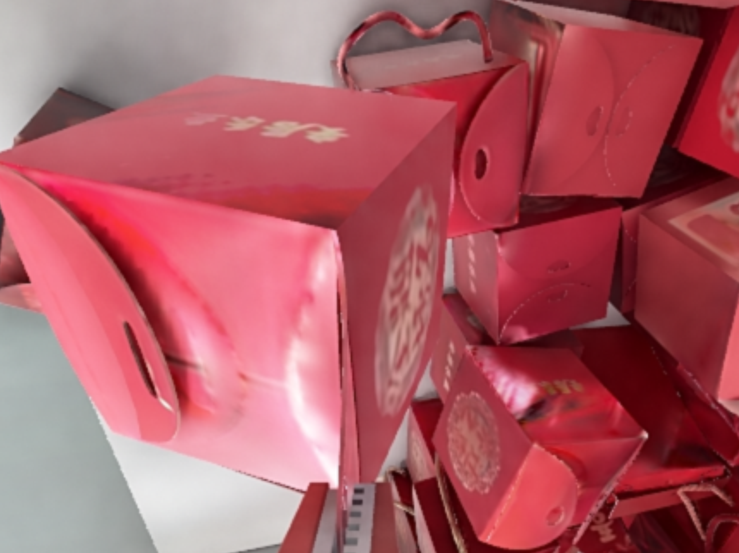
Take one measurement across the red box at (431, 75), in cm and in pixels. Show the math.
Real size ≈ 12.4 cm
Endpoints: (384, 12), (518, 191)
Size in pixels = sqrt((518 - 384)^2 + (191 - 12)^2) = 224 px
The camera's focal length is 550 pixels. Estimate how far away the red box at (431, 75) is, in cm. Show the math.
Distance = focal length * real size / size in pixels = 550 * 12.4 / 224 = 30.4 cm
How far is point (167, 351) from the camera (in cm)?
14.0
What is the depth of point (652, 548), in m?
0.549
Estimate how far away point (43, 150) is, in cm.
12.9
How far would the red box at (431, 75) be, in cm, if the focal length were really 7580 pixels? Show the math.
Distance = focal length * real size / size in pixels = 7580 * 12.4 / 224 = 419.6 cm
